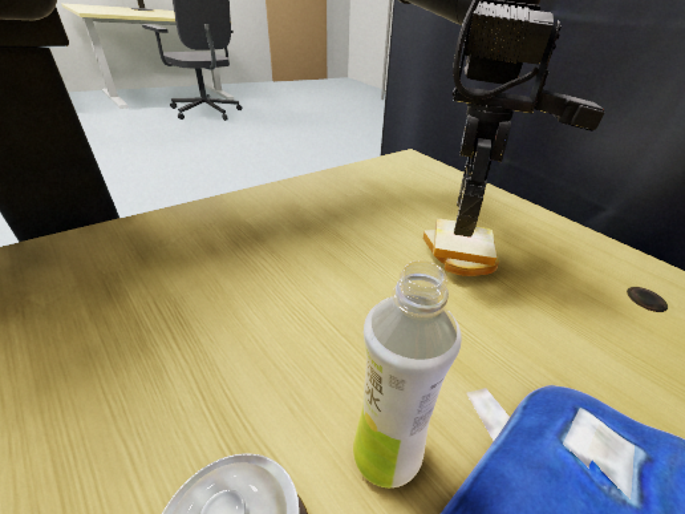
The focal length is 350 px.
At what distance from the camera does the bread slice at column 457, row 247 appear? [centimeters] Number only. 51.4
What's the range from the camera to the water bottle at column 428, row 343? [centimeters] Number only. 19.6
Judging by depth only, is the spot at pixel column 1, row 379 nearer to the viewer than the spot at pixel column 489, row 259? yes
